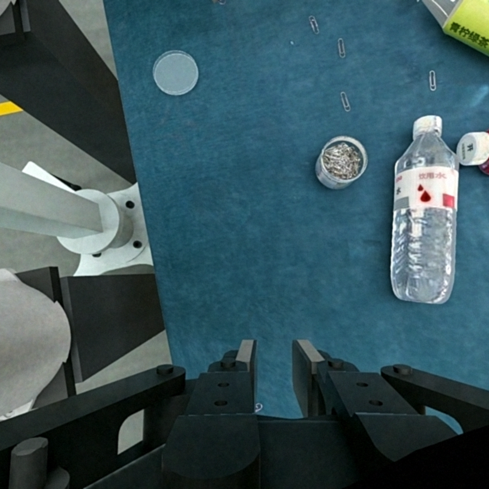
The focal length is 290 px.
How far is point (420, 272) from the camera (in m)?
0.331
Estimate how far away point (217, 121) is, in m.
0.412
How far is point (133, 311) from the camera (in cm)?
57.1
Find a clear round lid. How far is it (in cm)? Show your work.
Pixel: (183, 71)
Opposite edges: (167, 51), (183, 93)
Apparent size = sqrt((183 - 167)^2 + (93 - 51)^2) = 45 px
True size: about 6.5 cm
Distance = focal length * true size / apparent size = 290 * 6.5 / 45 = 41.9 cm
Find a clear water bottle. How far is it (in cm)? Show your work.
Pixel: (430, 173)
Opposite edges: (421, 302), (429, 131)
Apparent size = sqrt((429 - 421)^2 + (302 - 131)^2) = 171 px
True size: about 20.6 cm
Distance = focal length * true size / apparent size = 290 * 20.6 / 171 = 34.9 cm
